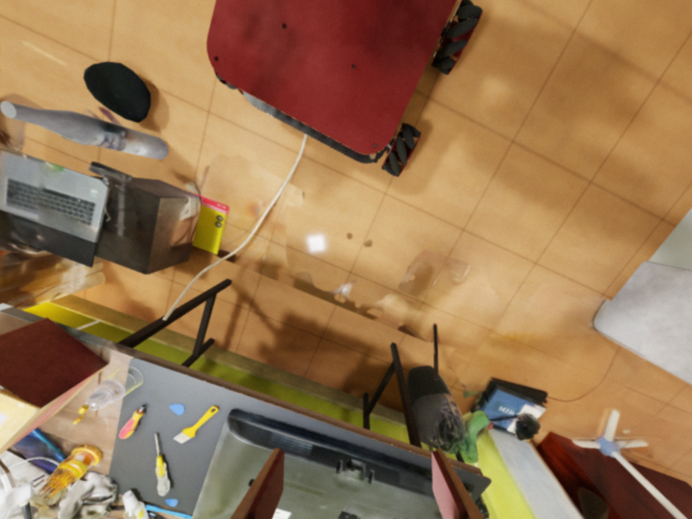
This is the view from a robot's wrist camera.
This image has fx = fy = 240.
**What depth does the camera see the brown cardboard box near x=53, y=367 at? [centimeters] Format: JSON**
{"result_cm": 41.6}

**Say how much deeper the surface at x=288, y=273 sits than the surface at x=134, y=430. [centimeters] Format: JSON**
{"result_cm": 65.5}

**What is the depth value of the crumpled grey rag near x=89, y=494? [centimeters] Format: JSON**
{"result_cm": 52.9}

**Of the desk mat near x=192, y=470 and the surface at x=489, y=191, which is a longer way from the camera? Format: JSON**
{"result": "surface at x=489, y=191"}

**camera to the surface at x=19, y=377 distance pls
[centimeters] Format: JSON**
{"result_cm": 38.1}

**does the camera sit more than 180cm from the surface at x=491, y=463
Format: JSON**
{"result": false}

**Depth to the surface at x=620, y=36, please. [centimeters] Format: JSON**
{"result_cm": 85.1}

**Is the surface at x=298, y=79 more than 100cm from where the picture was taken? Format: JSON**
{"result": false}

